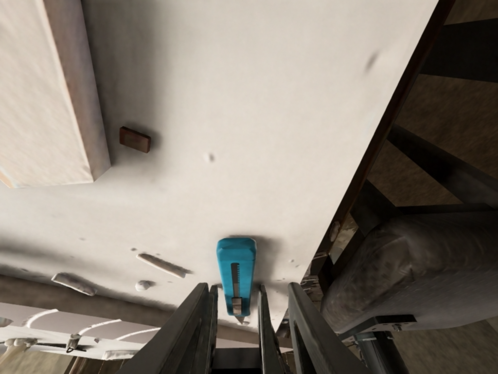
Input: How far in front of the end effector tip, along its axis, is the narrow blotchy strip located at <73, 285> in centimetres?
Output: Close to 2.4 centimetres.
Input: How far in front of the end effector tip, along its axis, is the blue utility knife located at <231, 260> in centimetres?
Output: Close to 1.0 centimetres.
Input: How far in front of the end effector tip, along its axis, is pixel <353, 257> in centimetres?
Output: Close to 14.6 centimetres.
Input: How far in front of the end effector tip, along its axis, is pixel <440, 49> in centimetres?
Output: Close to 15.4 centimetres.
Input: How far in front of the end effector tip, along its axis, is pixel <368, 228> in centimetres?
Output: Close to 15.3 centimetres.
Input: Find how much the blue utility knife located at <231, 260> is above or below the end effector axis, per the wrist camera. Report lengths in centimetres.
Output: About 1.1 centimetres up.
